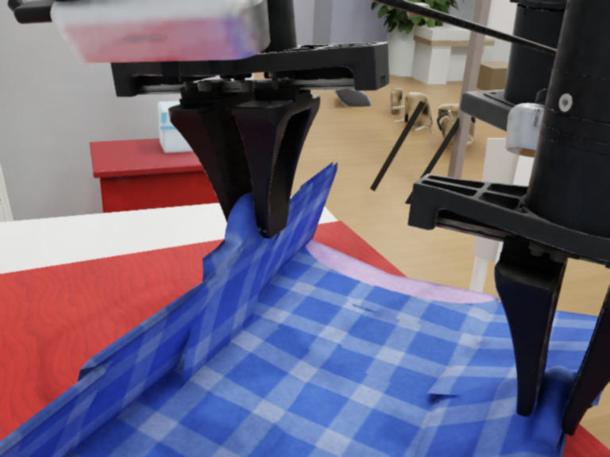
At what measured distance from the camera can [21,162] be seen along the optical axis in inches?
61.56

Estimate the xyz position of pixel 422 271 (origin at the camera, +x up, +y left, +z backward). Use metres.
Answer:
(-0.151, -0.410, -2.166)

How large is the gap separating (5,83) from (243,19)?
1.470 meters

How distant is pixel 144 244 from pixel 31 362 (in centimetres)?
30.5

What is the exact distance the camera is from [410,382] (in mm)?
350

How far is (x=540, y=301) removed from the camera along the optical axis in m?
0.233

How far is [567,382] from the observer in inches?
10.53

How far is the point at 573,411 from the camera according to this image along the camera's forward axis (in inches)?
9.83

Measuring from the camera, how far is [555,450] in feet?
0.848

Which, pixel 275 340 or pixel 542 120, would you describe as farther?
pixel 275 340

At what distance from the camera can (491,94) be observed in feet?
1.953

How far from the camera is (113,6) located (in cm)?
21.9

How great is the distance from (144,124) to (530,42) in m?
1.354

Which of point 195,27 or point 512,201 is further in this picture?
point 512,201

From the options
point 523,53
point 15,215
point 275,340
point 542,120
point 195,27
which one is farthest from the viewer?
point 15,215

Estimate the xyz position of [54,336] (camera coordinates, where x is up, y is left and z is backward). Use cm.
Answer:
(-6.6, 15.3, -38.1)

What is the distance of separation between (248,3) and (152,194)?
1.225 m
